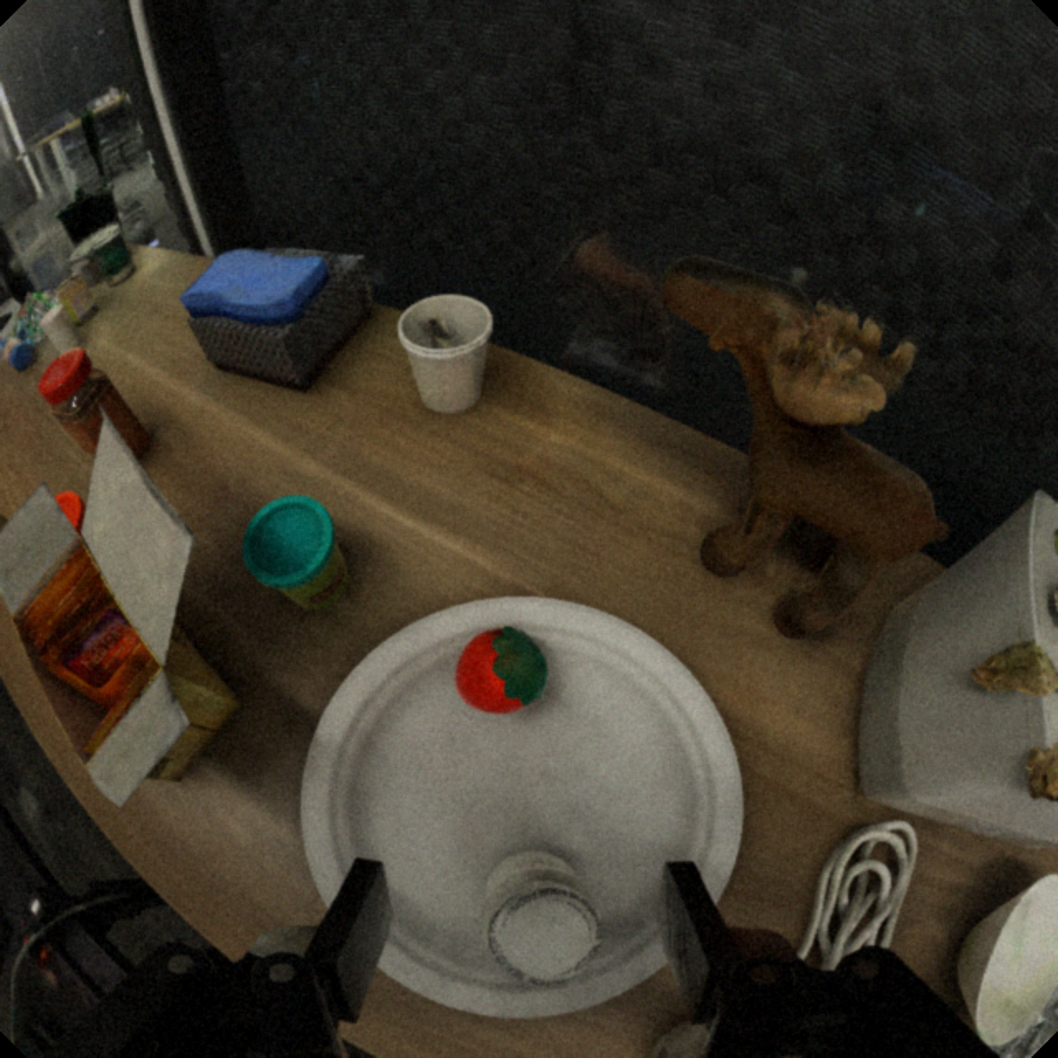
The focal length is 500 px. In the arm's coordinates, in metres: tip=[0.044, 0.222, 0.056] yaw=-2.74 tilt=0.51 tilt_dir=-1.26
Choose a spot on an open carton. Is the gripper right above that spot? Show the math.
Open carton: at (154, 728)
Where the gripper would land: (513, 834)
Gap right in the image ≈ -0.148 m
Gap up in the image ≈ 0.030 m
Image right, in the arm's axes = (cos(yaw), sin(yaw)) = (cos(-2.74), sin(-2.74)) = (-0.920, -0.391)
Image up, in the arm's axes = (-sin(yaw), cos(yaw)) = (0.391, -0.920)
Move = gap right × image right + gap up × image up = -0.148 × (-0.920, -0.391) + 0.030 × (0.391, -0.920) = (0.148, 0.030) m
New position = tip + move = (0.044, 0.222) + (0.148, 0.030) = (0.192, 0.252) m
Length of the move = √(0.148² + 0.030²) = 0.151 m
Lined up (within 0.02 m)? 0.151 ≥ 0.02, so no
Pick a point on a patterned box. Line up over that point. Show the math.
Patterned box: at (295, 366)
Where the gripper would land: (513, 834)
Gap right in the image ≈ -0.163 m
Gap up in the image ≈ 0.287 m
Image right, in the arm's axes = (cos(yaw), sin(yaw)) = (cos(-2.74), sin(-2.74)) = (-0.920, -0.391)
Image up, in the arm's axes = (-sin(yaw), cos(yaw)) = (0.391, -0.920)
Move = gap right × image right + gap up × image up = -0.163 × (-0.920, -0.391) + 0.287 × (0.391, -0.920) = (0.262, -0.200) m
New position = tip + move = (0.044, 0.222) + (0.262, -0.200) = (0.306, 0.022) m
Length of the move = √(0.262² + (-0.200)²) = 0.330 m
Lined up before the move (within 0.02 m)? 0.330 ≥ 0.02, so no
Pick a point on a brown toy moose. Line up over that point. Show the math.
Brown toy moose: at (809, 460)
Where the gripper would land: (513, 834)
Gap right in the image ≈ 0.131 m
Gap up in the image ≈ 0.152 m
Image right, in the arm's axes = (cos(yaw), sin(yaw)) = (cos(-2.74), sin(-2.74)) = (-0.920, -0.391)
Image up, in the arm's axes = (-sin(yaw), cos(yaw)) = (0.391, -0.920)
Move = gap right × image right + gap up × image up = 0.131 × (-0.920, -0.391) + 0.152 × (0.391, -0.920) = (-0.061, -0.191) m
New position = tip + move = (0.044, 0.222) + (-0.061, -0.191) = (-0.017, 0.031) m
Length of the move = √((-0.061)² + (-0.191)²) = 0.201 m
Lined up before the move (within 0.02 m)? 0.201 ≥ 0.02, so no
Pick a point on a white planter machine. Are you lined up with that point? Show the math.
White planter machine: at (923, 728)
Where the gripper would land: (513, 834)
Gap right in the image ≈ 0.203 m
Gap up in the image ≈ 0.027 m
Image right, in the arm's axes = (cos(yaw), sin(yaw)) = (cos(-2.74), sin(-2.74)) = (-0.920, -0.391)
Image up, in the arm's axes = (-sin(yaw), cos(yaw)) = (0.391, -0.920)
Move = gap right × image right + gap up × image up = 0.203 × (-0.920, -0.391) + 0.027 × (0.391, -0.920) = (-0.176, -0.104) m
New position = tip + move = (0.044, 0.222) + (-0.176, -0.104) = (-0.132, 0.118) m
Length of the move = √((-0.176)² + (-0.104)²) = 0.204 m
Lined up (within 0.02 m)? 0.204 ≥ 0.02, so no
